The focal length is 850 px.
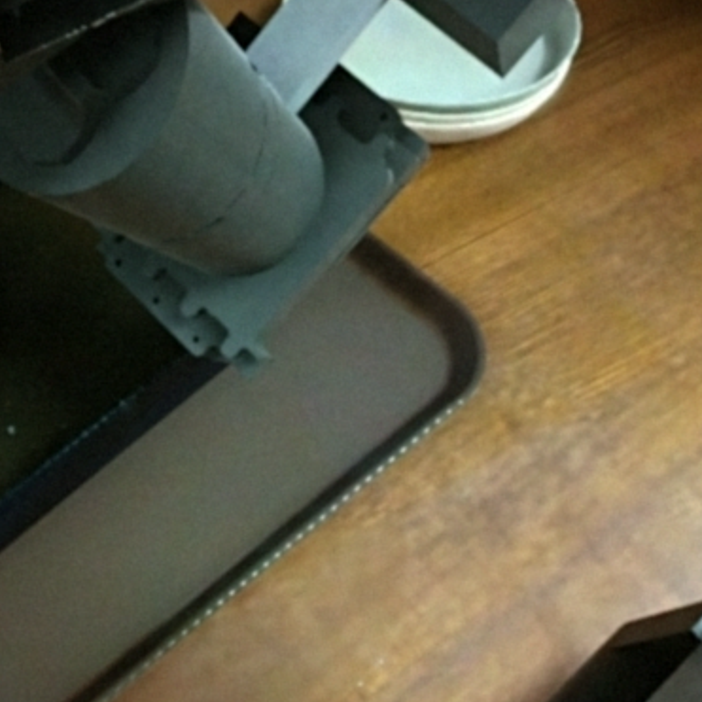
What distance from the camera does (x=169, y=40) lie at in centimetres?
17.0

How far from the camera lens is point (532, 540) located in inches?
15.29

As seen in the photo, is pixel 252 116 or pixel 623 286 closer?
pixel 252 116

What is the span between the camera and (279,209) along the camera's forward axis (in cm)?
23.9

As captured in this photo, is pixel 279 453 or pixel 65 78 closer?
pixel 65 78

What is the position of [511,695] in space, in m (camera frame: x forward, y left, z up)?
(0.345, -0.065, -0.141)

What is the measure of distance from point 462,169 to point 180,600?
1.035ft

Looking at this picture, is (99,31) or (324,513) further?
(324,513)

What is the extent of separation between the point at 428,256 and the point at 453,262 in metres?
0.014

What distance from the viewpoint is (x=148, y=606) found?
1.140 feet

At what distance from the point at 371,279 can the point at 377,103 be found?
200 mm

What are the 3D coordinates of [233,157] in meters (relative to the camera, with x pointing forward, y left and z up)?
(0.201, 0.028, 0.045)

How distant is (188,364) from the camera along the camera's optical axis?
1.122 feet

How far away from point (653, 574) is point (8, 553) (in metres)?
0.286

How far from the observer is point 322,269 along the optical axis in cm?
27.4

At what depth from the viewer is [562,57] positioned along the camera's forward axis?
21.94 inches

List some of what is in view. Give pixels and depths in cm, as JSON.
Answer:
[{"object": "white plate", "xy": [470, 131], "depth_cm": 52.7}]

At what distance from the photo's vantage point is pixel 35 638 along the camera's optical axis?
334 mm
